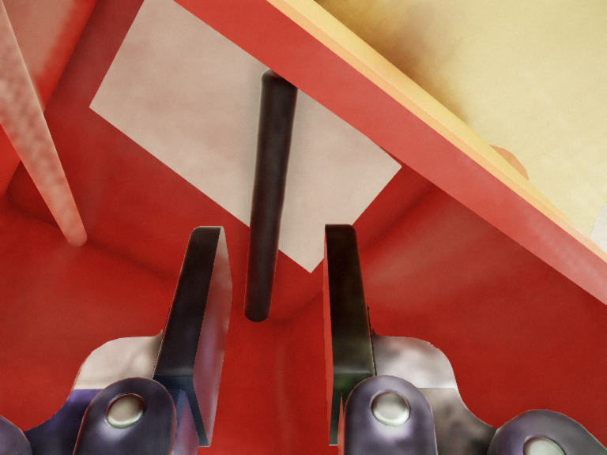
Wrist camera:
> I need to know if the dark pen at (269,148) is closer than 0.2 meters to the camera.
Yes
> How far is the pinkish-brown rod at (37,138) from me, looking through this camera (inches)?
The camera is 3.0 inches from the pinkish-brown rod at (37,138).
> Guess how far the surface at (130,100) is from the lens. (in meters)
The surface at (130,100) sits about 0.135 meters away.
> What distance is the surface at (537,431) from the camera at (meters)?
Roughly 0.064 meters from the viewpoint.
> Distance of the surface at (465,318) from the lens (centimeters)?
It's roughly 13.2 centimeters from the lens.
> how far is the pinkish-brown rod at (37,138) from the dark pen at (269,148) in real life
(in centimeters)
Looks like 6.7 centimeters.
